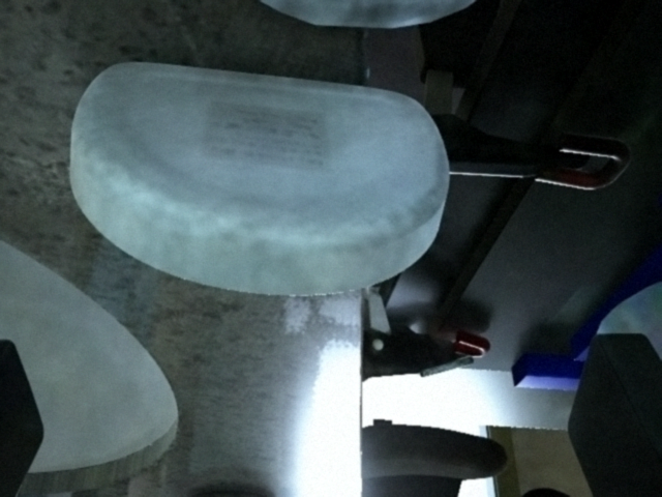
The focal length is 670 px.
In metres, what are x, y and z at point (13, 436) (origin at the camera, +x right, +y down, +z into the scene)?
(-0.046, 0.027, 0.097)

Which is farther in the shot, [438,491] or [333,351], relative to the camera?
[438,491]

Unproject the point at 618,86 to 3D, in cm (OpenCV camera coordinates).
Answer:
(13.0, -7.3, 30.4)

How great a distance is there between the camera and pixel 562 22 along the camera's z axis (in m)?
0.29

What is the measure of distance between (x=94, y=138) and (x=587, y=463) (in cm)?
9.9

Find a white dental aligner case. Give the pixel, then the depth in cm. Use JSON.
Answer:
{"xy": [276, 216], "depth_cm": 11.2}

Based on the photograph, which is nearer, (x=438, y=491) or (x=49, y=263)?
(x=49, y=263)

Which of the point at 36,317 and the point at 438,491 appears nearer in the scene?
the point at 36,317

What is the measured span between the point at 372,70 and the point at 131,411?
96.2 centimetres

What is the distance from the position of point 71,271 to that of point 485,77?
0.674ft

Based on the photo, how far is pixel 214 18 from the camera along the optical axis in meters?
0.16

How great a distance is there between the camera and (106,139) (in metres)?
0.12

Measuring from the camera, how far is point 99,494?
512mm

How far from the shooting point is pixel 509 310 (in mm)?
469

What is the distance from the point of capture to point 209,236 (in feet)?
0.36

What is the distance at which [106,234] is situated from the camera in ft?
0.39

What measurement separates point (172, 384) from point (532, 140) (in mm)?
225

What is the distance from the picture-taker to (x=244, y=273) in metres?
0.11
